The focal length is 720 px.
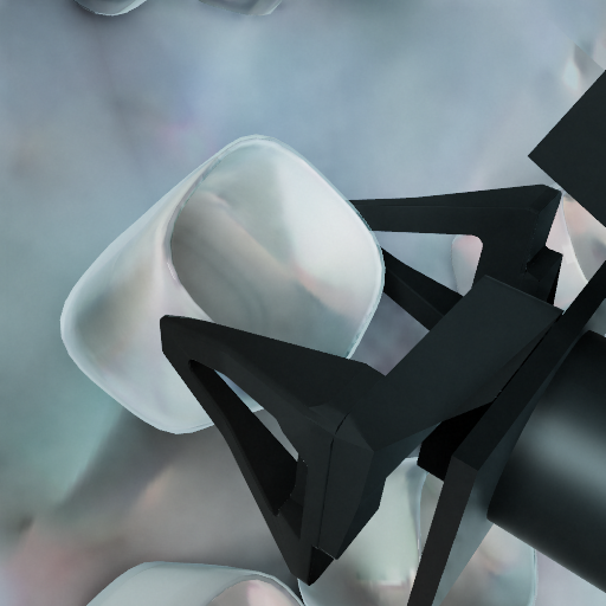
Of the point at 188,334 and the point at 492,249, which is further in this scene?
the point at 492,249

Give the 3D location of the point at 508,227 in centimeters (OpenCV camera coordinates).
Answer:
(6.1, -2.2, 21.5)

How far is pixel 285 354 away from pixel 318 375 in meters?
0.014

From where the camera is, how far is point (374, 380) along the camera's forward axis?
0.156 metres

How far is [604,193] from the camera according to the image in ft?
0.417

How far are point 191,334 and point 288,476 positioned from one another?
1.85 inches

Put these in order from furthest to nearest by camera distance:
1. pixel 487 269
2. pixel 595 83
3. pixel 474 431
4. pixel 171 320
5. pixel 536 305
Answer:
pixel 487 269 → pixel 171 320 → pixel 536 305 → pixel 474 431 → pixel 595 83

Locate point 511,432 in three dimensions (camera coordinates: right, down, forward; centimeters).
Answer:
(4.5, 2.8, 15.3)

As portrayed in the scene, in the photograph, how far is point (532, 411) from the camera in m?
0.164

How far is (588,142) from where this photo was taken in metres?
0.124

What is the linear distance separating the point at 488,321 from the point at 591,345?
0.085 ft

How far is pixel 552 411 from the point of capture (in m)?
0.165

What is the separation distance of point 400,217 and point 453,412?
9.5 cm

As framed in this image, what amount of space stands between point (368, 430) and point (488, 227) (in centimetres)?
9.8

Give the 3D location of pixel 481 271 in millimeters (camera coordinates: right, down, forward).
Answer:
(57, -10, 229)

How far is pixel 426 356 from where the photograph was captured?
6.46 inches

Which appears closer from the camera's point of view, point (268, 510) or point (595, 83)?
point (595, 83)

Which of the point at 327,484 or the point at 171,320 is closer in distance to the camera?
the point at 327,484

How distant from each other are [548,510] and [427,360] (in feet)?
0.146

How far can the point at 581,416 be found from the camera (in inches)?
6.40

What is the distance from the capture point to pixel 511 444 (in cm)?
16.2

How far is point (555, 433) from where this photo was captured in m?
0.163

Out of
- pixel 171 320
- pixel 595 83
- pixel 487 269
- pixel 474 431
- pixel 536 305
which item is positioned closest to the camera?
pixel 595 83
